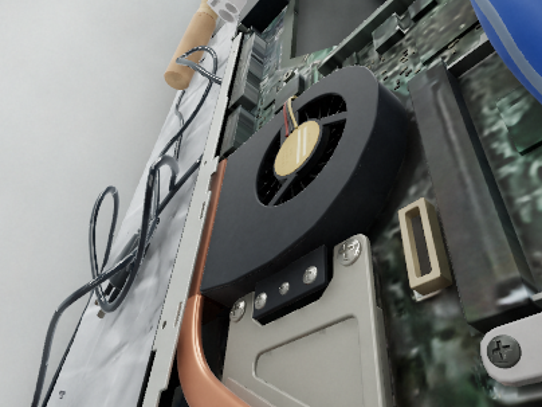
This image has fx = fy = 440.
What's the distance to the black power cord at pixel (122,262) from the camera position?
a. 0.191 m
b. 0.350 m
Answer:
a
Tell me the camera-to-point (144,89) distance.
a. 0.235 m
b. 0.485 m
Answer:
b
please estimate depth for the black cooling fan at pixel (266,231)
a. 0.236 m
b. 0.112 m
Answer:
b
